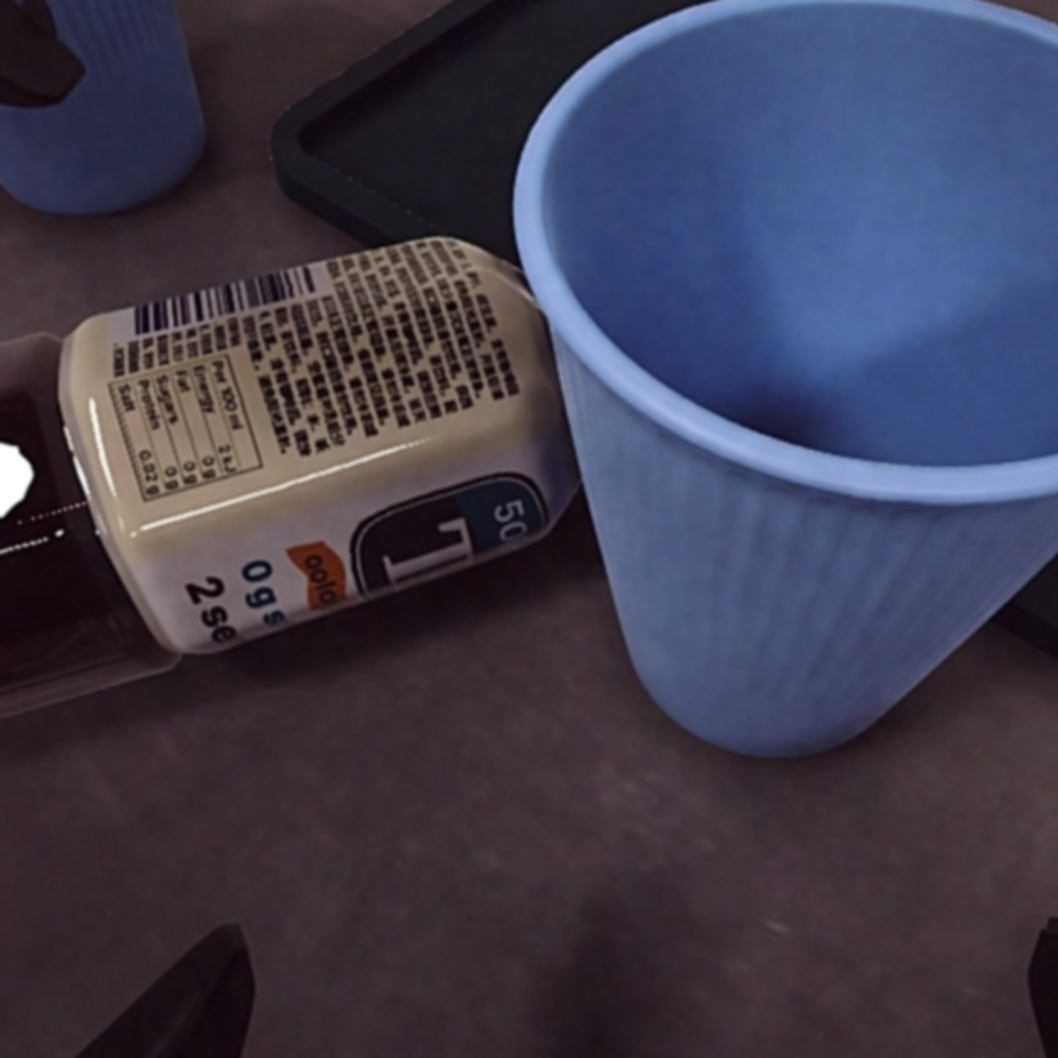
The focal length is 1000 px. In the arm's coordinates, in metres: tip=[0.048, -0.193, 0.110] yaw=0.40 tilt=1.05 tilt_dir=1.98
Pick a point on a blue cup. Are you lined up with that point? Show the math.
Blue cup: pixel (943, 280)
Going straight down, the gripper lands at: (625, 1031)
Gap right in the image ≈ 0.051 m
Gap up in the image ≈ 0.101 m
Image right, in the arm's axes = (cos(yaw), sin(yaw)) = (cos(0.40), sin(0.40)) = (0.921, 0.389)
Image up, in the arm's axes = (-sin(yaw), cos(yaw)) = (-0.389, 0.921)
Move = gap right × image right + gap up × image up = 0.051 × (0.921, 0.389) + 0.101 × (-0.389, 0.921) = (0.008, 0.113) m
New position = tip + move = (0.048, -0.193) + (0.008, 0.113) = (0.056, -0.080) m
Length of the move = √(0.008² + 0.113²) = 0.113 m
Lined up (within 0.02 m)? 0.113 ≥ 0.02, so no
